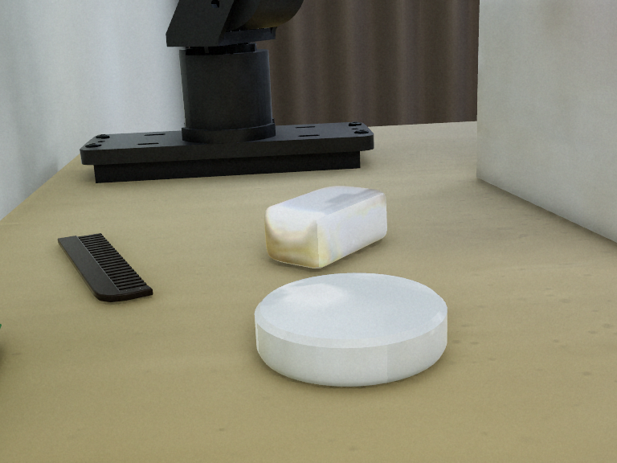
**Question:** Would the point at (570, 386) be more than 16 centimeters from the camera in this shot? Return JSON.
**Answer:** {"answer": true}

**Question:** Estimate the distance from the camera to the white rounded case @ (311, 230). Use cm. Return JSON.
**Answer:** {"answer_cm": 34.1}

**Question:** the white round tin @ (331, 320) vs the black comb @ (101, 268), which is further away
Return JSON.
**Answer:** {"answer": "black comb"}

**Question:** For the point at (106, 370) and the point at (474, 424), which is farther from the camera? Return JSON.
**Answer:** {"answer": "point at (106, 370)"}

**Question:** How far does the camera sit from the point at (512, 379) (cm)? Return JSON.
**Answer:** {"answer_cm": 24.3}

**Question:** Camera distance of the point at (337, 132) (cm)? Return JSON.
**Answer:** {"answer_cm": 56.8}

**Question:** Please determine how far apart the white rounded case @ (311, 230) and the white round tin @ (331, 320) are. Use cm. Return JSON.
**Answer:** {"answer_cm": 9.3}

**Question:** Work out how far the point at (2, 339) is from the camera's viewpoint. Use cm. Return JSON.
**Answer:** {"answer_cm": 29.2}

